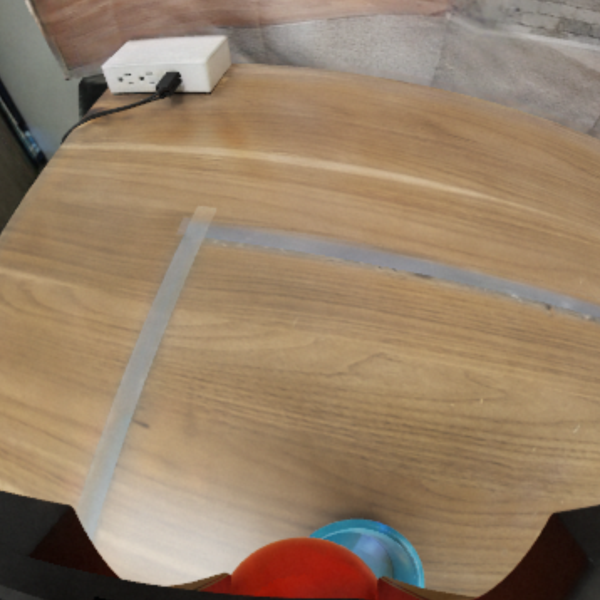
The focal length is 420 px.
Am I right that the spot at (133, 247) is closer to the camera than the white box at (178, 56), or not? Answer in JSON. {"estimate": true}
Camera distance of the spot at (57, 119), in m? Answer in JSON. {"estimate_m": 1.446}
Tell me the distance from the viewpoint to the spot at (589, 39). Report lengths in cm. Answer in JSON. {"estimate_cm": 34.7}
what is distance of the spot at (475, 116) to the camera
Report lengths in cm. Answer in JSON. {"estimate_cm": 41.8}
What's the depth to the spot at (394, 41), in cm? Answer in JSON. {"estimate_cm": 44.3}
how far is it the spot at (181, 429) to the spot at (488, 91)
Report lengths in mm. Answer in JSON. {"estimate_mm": 521}
